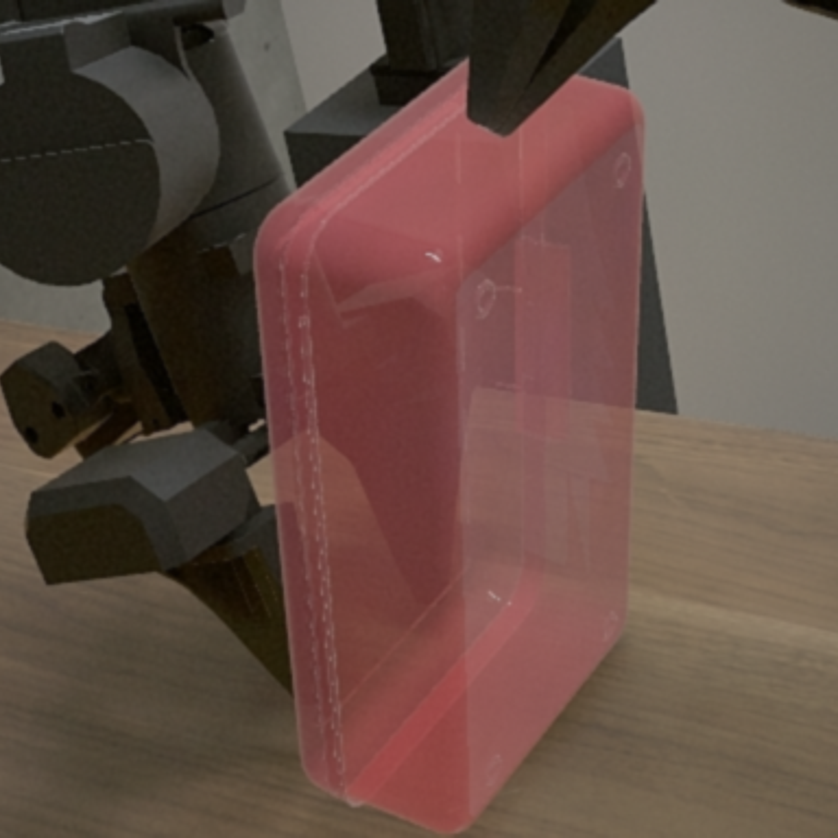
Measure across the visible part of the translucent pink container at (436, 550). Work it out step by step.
Physical span ≈ 21.8 cm
Edge pixels: (426, 828), (454, 67)
Span in the image = √((454 − 426)² + (828 − 67)²) = 762 px
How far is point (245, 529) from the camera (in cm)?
59.4
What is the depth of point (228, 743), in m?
0.668
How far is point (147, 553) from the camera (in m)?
0.569
